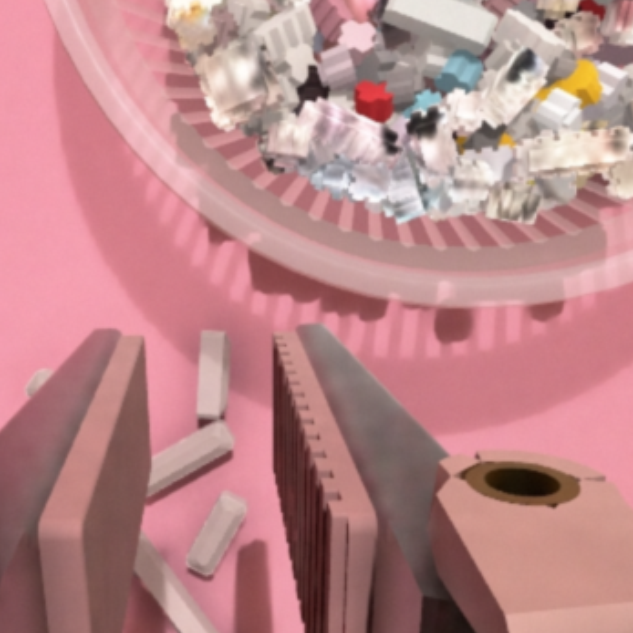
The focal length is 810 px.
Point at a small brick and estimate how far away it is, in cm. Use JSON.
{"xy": [214, 358], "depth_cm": 18.7}
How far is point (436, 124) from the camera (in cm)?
14.9
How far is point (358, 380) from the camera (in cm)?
8.2
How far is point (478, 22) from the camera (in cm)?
15.0
